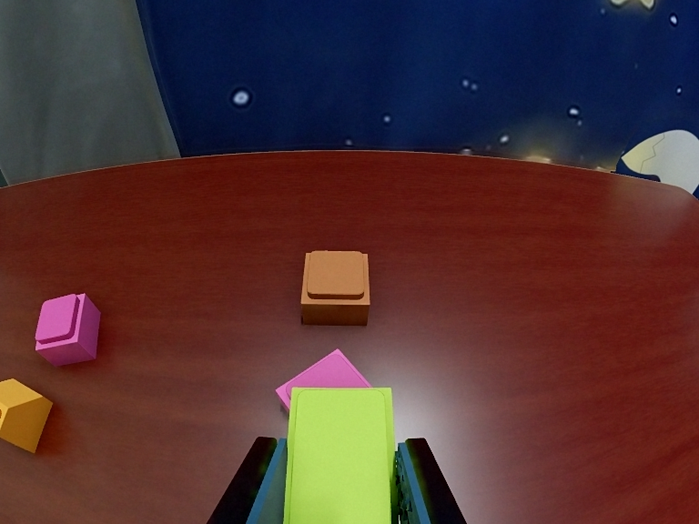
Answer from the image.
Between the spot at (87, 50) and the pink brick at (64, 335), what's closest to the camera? The pink brick at (64, 335)
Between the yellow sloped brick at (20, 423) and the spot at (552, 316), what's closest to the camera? The yellow sloped brick at (20, 423)
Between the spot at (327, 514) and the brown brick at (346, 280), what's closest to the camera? The spot at (327, 514)
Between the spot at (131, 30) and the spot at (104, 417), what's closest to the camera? The spot at (104, 417)
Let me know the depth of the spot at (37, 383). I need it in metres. About 0.133 m
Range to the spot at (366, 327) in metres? About 0.172 m
